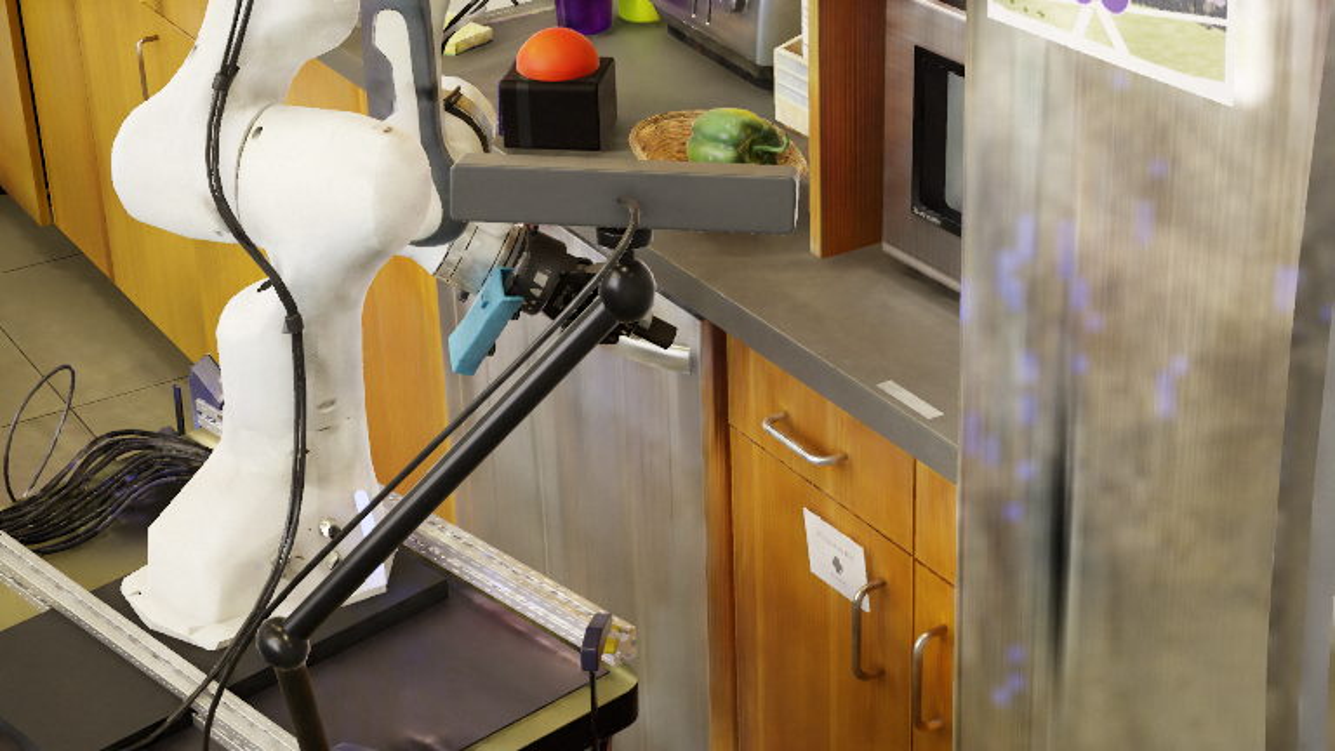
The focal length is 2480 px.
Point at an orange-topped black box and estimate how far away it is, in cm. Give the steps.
Location: (544, 80)
Opposite edges: (556, 149), (560, 27)
Span in pixels = sqrt((560 - 556)^2 + (149 - 27)^2) = 122 px
Physical span: about 12.7 cm
Distance from the camera = focal length * physical span / span in pixels = 2480 * 12.7 / 122 = 258.2 cm
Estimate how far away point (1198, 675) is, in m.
1.509
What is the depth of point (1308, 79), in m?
1.288
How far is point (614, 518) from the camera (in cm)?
262.4
